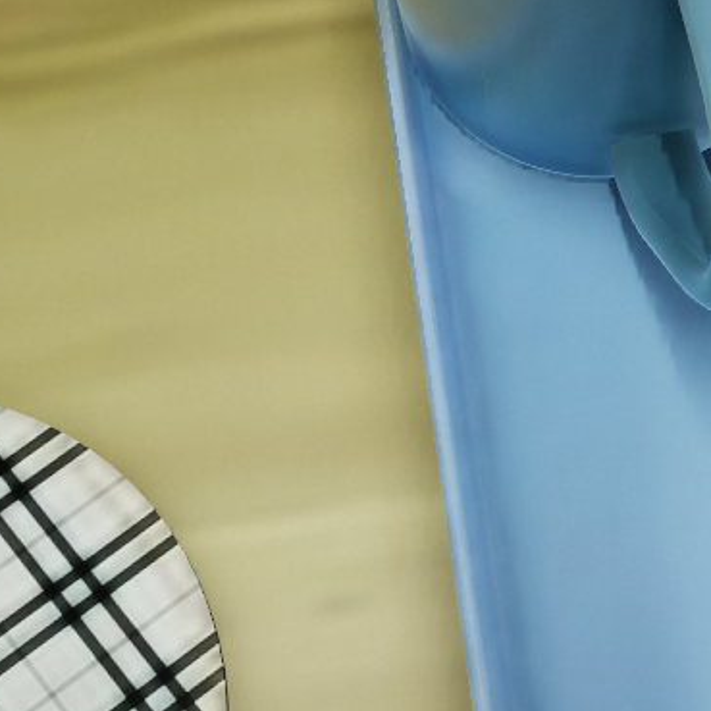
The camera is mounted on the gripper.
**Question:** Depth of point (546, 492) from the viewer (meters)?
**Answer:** About 0.252 m.

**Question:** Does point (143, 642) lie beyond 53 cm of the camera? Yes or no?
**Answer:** No.

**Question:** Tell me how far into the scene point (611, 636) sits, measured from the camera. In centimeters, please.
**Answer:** About 24.4 cm.

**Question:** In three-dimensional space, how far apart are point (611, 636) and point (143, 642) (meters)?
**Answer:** About 0.072 m.

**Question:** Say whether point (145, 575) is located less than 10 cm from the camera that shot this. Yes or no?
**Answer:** No.

